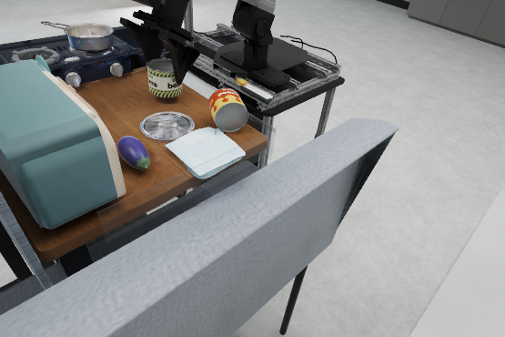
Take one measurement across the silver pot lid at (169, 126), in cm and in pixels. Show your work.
Physical span ≈ 9.9 cm
Opposite edges: (140, 126), (194, 126)
Span in pixels = 194 - 140 = 54 px
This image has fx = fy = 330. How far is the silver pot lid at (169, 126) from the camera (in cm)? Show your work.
Distance from the camera = focal length * physical span / span in pixels = 330 * 9.9 / 54 = 60.5 cm
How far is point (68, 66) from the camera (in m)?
0.69
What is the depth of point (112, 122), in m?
0.63
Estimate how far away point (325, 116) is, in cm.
108.7
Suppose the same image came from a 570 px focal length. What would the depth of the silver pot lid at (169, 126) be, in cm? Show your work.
Distance from the camera = focal length * physical span / span in pixels = 570 * 9.9 / 54 = 104.5 cm
